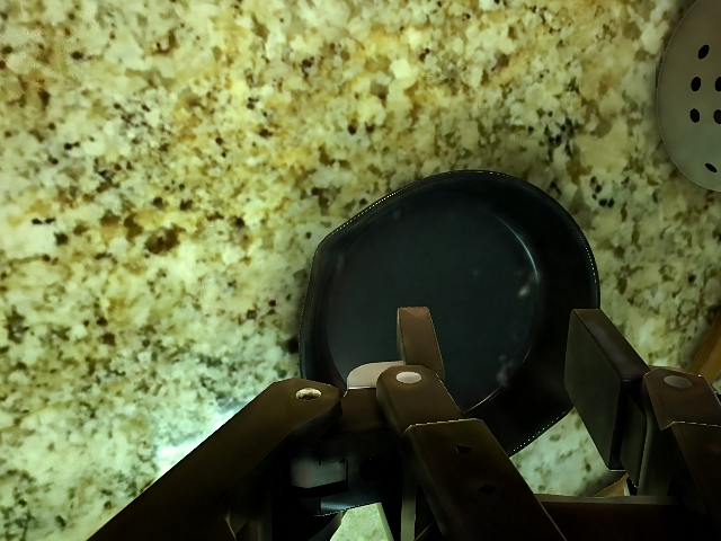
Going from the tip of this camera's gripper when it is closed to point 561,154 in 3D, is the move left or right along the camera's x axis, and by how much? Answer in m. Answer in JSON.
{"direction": "right", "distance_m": 0.072}

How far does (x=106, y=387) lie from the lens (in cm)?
31.1

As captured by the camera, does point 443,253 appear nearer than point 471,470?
No

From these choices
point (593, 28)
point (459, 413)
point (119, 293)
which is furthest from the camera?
point (593, 28)

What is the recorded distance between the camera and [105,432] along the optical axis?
12.45 inches

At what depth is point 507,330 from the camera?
370 mm

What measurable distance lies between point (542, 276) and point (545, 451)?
0.113 metres

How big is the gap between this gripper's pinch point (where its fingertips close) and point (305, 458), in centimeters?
7.1

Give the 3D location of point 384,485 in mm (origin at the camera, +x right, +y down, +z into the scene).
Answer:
(4, 38, 122)

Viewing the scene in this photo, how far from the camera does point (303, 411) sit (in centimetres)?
11.3

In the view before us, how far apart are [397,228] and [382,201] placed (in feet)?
0.133

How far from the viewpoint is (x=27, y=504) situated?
313 millimetres

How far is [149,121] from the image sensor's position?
289mm

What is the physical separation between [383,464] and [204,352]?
0.705 ft

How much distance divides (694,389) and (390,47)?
23.5 centimetres

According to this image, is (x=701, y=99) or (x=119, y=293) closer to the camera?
(x=119, y=293)

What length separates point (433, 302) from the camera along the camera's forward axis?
35.0 cm

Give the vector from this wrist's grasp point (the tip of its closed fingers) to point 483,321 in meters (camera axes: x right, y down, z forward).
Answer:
(0.032, 0.009, 0.193)

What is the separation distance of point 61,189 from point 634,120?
0.950ft

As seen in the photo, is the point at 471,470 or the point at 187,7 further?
the point at 187,7

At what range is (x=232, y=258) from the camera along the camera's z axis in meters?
0.316

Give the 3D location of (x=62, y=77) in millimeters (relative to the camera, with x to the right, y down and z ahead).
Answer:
(-120, -78, 275)

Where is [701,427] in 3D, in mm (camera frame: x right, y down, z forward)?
(50, 23, 100)

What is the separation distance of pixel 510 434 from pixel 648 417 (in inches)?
9.88

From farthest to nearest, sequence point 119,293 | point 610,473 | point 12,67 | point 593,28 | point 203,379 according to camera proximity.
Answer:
point 610,473
point 593,28
point 203,379
point 119,293
point 12,67

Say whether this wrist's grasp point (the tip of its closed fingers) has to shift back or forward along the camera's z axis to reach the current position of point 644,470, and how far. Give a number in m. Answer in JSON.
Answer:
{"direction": "back", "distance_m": 0.054}

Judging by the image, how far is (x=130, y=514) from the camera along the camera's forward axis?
0.286ft
